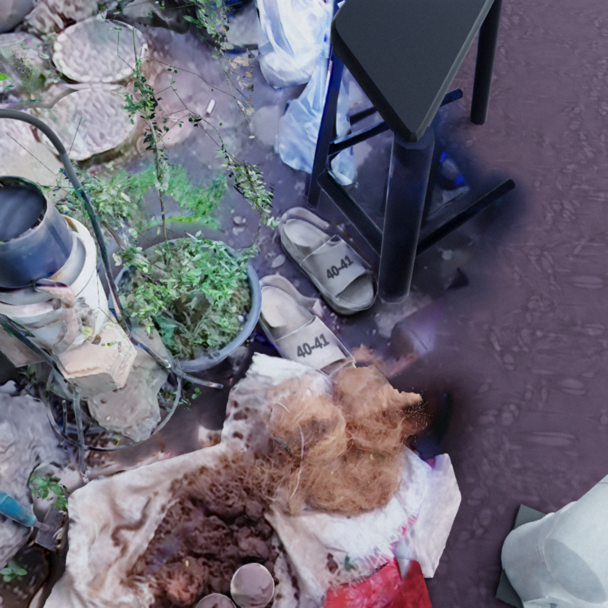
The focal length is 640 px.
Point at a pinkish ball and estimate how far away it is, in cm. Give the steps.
Position in the image: (249, 586)
Edges: (230, 585), (274, 585)
Span in pixels = 274 − 230 = 44 px
Real span ≈ 6.9 cm
Distance from the camera = focal length × real span / span in pixels = 640 × 6.9 / 44 = 100.4 cm
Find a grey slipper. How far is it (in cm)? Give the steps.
Position in the image: (357, 293)
Edges: (287, 220), (372, 305)
Span in pixels = √((372 − 287)² + (305 − 220)²) = 120 px
Real span ≈ 28.1 cm
Distance from the camera = focal length × real span / span in pixels = 640 × 28.1 / 120 = 149.9 cm
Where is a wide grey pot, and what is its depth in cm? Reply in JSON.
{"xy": [219, 275], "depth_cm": 129.9}
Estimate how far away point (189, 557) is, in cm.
105.8
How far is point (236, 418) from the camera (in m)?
1.214
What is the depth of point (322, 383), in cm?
122.8
